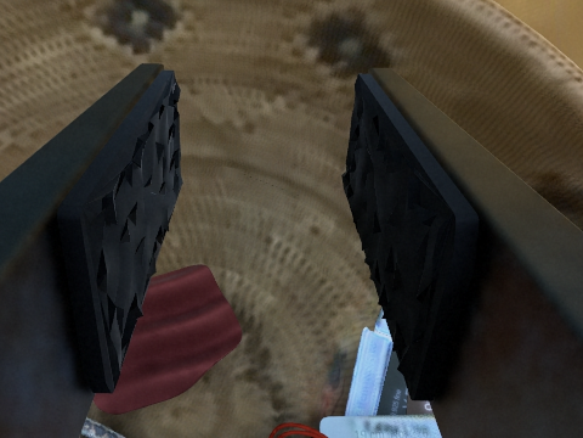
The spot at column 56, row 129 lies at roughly 177 millimetres from the camera.
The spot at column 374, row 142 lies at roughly 72 millimetres from the camera.
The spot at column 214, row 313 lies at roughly 154 millimetres from the camera.
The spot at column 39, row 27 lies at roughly 162 millimetres from the camera.
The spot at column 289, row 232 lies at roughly 174 millimetres from the camera.
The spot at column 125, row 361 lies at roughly 154 millimetres from the camera.
